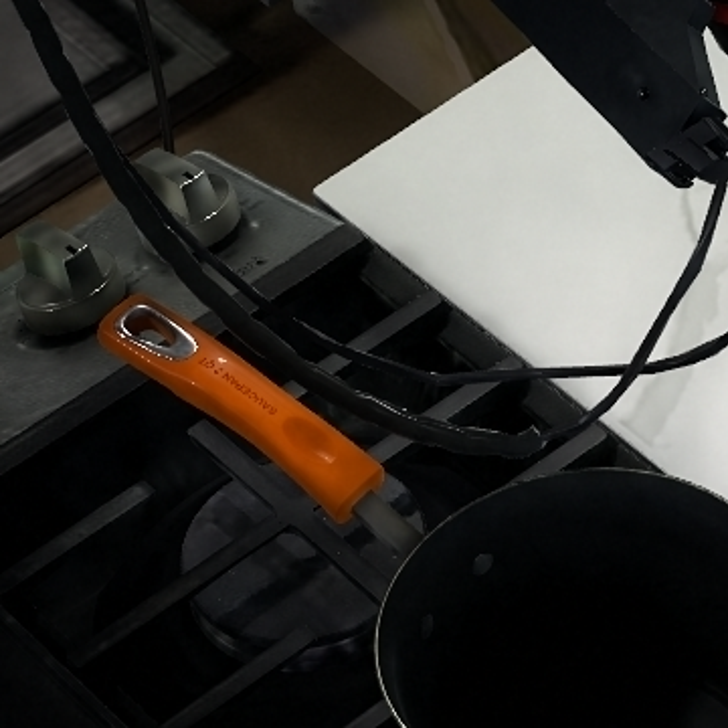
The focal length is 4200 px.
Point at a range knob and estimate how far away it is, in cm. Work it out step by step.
Position in the image: (87, 284)
Edges: (22, 278), (123, 275)
Apparent size = √((123 − 22)² + (278 − 275)²) = 101 px
Actual size ≈ 5.0 cm
Distance = focal length × actual size ÷ apparent size = 4200 × 5.0 ÷ 101 = 207.9 cm
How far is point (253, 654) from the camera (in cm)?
187.7
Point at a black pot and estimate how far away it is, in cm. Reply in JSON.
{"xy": [532, 585], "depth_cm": 175.8}
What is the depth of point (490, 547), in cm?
173.2
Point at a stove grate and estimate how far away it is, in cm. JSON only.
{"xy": [233, 686], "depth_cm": 180.9}
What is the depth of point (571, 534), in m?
1.744
